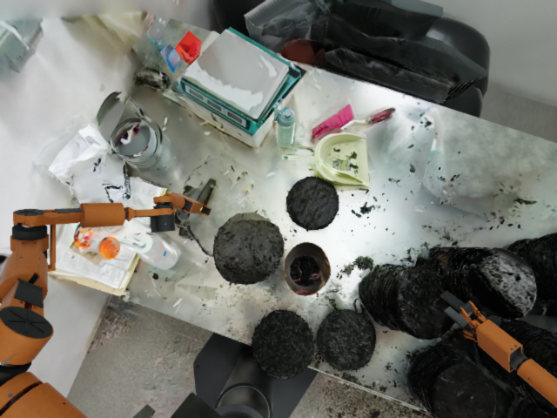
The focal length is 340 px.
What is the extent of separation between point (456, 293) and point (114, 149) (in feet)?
4.04

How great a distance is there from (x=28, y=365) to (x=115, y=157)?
3.203ft

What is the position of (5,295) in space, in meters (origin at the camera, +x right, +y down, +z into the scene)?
(-0.433, 0.138, 0.542)

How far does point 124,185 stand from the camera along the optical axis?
134.7 centimetres

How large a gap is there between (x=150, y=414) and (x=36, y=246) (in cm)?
44.6

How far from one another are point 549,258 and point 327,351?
78.0 cm

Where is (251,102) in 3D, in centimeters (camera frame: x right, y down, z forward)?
(-9.8, -37.9, 121.4)

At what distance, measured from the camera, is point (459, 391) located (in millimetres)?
1058

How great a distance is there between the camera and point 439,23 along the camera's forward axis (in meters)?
1.69

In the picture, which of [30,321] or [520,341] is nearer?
[30,321]

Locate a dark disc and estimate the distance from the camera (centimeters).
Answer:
(279, 338), 113.7 centimeters

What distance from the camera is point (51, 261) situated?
0.79 metres

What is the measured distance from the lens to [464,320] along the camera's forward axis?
0.88 metres

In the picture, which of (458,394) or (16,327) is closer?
(16,327)

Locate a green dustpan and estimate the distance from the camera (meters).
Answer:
(351,165), 1.403 meters

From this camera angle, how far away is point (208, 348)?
1.50 m

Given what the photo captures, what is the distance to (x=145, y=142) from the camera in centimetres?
132.2

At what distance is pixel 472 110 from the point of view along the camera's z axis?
169.4 cm

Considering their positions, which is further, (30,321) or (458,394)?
(458,394)
